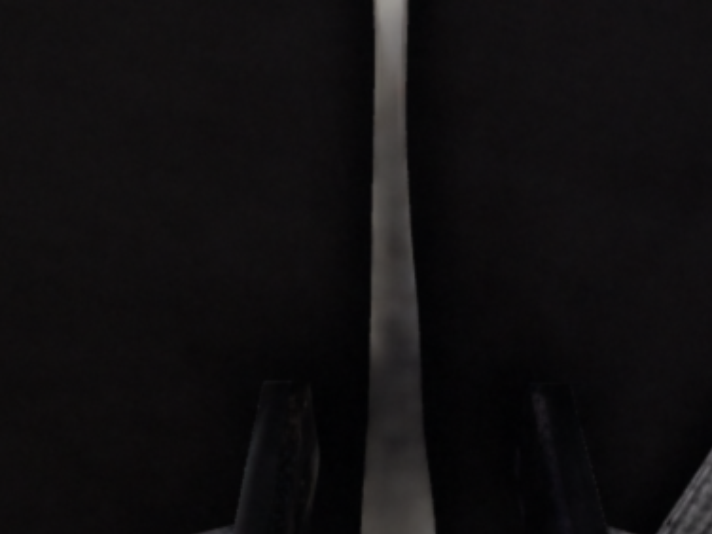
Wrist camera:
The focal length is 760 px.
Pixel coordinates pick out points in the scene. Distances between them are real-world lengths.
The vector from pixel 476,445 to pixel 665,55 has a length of 7 centimeters.
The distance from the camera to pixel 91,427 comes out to 13 centimeters.
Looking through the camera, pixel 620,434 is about 13 centimeters away.
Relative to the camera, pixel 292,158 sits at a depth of 12 centimeters.
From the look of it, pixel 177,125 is 13 centimeters from the camera.
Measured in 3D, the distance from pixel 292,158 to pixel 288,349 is 3 centimeters.
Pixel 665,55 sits 12 centimeters from the camera.
